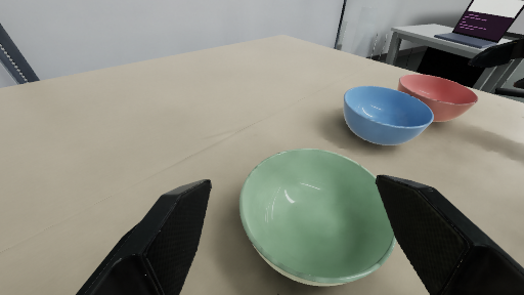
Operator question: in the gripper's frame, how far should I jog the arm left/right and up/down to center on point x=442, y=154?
right by 250 mm, then down by 94 mm
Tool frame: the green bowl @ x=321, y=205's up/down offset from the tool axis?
down by 100 mm
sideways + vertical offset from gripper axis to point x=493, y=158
right by 333 mm, then down by 101 mm
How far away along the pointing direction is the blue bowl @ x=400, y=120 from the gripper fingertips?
264 mm
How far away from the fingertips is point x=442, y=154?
337 mm
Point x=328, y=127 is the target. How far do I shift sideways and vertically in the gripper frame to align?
right by 75 mm, then down by 68 mm
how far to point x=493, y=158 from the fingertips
402 mm
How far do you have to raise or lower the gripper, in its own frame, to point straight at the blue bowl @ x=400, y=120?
down by 57 mm
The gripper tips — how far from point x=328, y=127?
281 mm
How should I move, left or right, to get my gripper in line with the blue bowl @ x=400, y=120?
right
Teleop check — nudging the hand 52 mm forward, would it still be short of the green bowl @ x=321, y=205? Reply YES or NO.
YES
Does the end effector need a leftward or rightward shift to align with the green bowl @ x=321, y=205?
right
